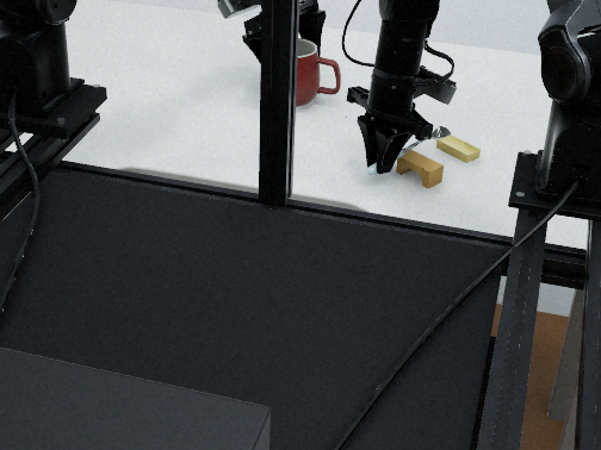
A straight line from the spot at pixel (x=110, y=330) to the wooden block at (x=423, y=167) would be 60.2 centimetres long.
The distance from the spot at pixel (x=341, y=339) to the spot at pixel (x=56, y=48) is 49.1 centimetres.
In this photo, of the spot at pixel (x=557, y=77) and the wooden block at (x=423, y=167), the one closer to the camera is the spot at pixel (x=557, y=77).
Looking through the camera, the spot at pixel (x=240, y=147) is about 144.4 centimetres away.
